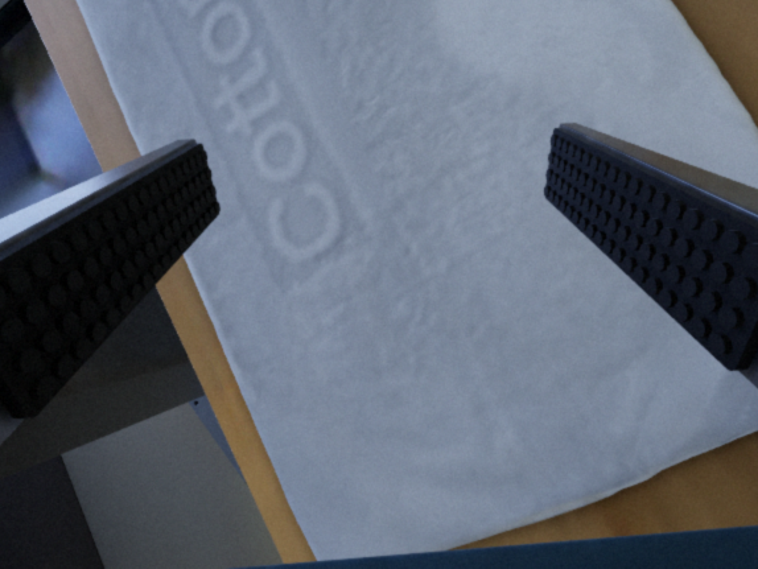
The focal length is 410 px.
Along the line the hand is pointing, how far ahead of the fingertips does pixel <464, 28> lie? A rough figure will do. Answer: 7in.
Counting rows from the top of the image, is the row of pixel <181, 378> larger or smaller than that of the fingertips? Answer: Larger.
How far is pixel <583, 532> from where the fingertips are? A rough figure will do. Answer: 10in.
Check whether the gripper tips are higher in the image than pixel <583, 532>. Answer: Yes.
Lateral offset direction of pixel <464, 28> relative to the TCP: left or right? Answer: Right.
